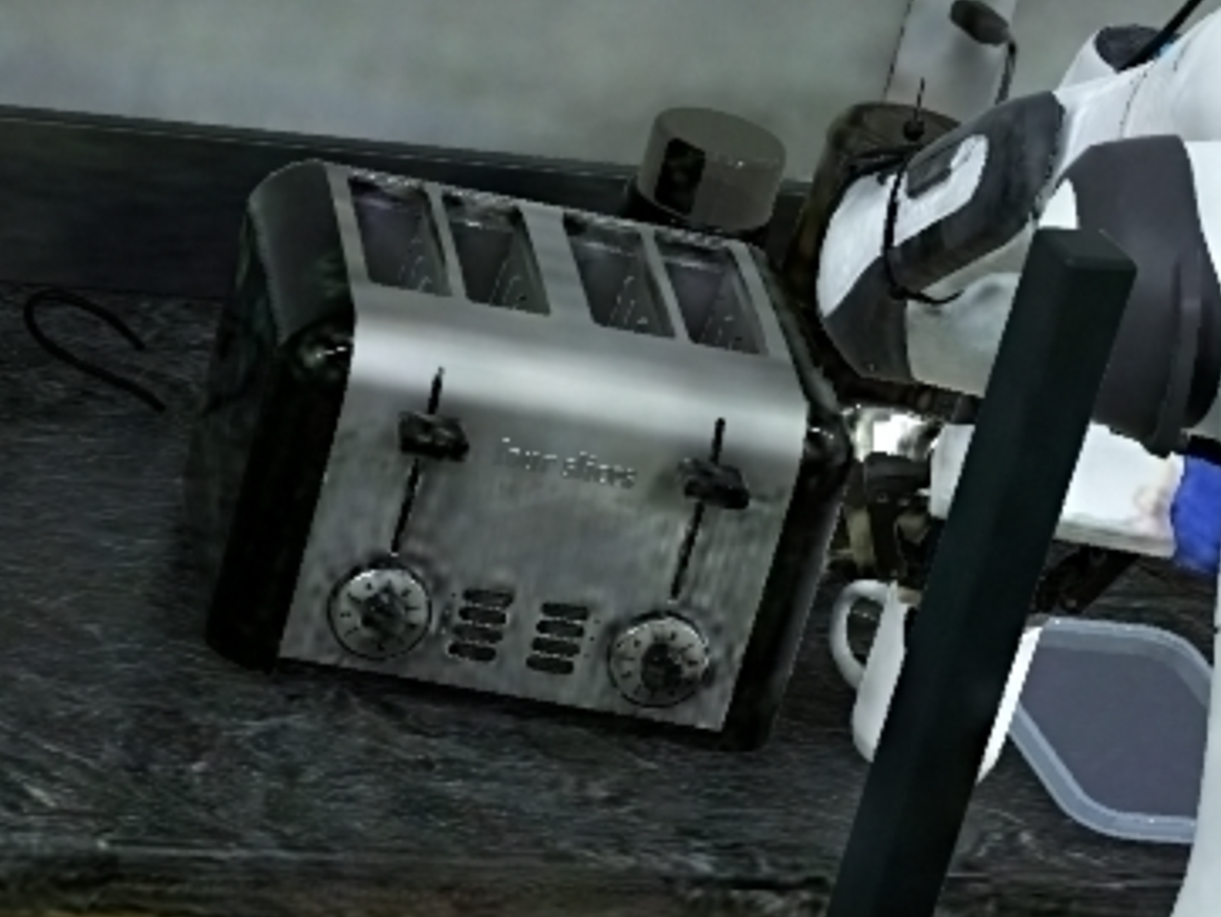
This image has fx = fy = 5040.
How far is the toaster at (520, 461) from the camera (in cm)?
259.4
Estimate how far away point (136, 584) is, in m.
2.502
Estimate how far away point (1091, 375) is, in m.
1.339
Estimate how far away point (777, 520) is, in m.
2.440
